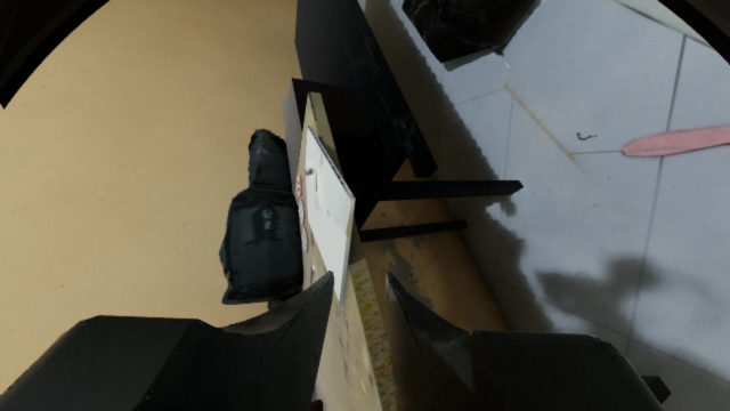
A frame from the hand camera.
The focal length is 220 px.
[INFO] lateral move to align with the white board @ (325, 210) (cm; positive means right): -4.3
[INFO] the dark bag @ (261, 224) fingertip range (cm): 34.7
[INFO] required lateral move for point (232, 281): left
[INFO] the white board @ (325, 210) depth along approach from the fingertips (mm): 102
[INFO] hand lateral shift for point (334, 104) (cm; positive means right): -7.4
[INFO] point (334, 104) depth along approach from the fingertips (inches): 16.1
